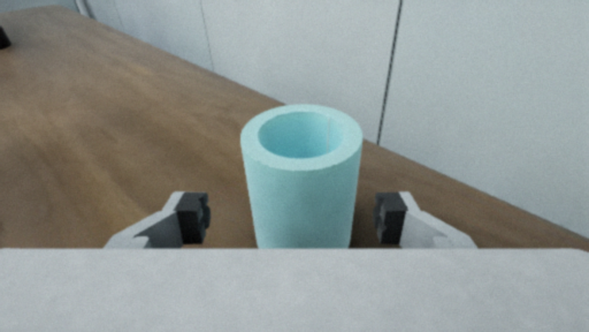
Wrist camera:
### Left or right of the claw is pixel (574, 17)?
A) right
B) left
A

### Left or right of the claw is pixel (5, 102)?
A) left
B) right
A

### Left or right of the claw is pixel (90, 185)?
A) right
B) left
B

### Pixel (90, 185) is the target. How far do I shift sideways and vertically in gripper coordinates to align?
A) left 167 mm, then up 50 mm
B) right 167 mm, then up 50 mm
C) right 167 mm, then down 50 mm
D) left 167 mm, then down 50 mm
D

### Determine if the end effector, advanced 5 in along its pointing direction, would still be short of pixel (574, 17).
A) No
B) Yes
A

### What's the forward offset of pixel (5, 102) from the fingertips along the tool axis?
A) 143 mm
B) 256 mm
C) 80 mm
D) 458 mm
B

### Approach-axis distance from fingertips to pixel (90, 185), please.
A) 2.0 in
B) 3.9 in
B

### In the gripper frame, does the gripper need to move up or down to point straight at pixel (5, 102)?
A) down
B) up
A

